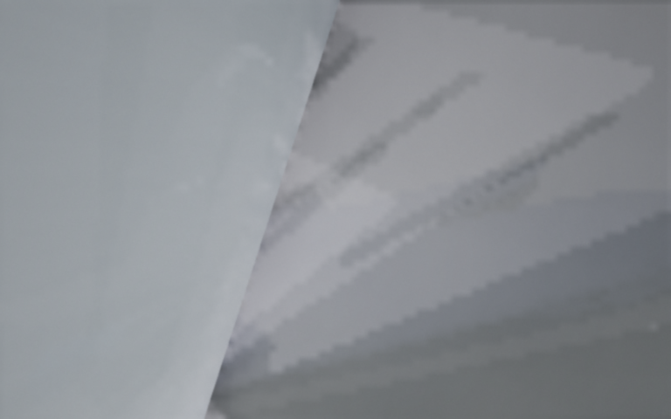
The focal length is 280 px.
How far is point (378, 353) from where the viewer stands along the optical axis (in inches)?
10.70

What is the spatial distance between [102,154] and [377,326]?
242mm

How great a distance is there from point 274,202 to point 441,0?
21.3 centimetres

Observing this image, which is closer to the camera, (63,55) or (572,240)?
(63,55)

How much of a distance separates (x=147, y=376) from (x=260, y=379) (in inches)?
5.76

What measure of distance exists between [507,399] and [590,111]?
9.12 inches

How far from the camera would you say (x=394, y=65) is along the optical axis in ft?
0.730

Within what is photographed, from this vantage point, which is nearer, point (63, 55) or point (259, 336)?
point (63, 55)

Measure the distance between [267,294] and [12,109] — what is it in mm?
251

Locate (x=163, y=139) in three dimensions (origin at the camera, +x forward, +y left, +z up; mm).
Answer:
(138, 83, 34)

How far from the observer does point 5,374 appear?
0.119 metres

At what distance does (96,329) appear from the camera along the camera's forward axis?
0.497 ft

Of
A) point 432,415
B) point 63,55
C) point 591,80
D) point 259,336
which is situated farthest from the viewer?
point 259,336

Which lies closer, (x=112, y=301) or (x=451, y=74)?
(x=112, y=301)

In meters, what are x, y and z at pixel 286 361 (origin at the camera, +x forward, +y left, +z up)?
(0.312, 0.054, -0.167)

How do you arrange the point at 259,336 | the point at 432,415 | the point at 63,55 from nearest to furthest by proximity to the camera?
the point at 63,55 → the point at 432,415 → the point at 259,336

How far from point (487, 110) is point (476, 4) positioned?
72mm

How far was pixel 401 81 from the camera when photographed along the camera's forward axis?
223 millimetres

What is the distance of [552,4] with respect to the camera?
185 millimetres

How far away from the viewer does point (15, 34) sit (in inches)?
3.16

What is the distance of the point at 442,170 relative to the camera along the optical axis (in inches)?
8.83

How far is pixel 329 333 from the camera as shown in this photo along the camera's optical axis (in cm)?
28.6

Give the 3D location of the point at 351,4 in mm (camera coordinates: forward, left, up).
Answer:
(225, -13, 162)
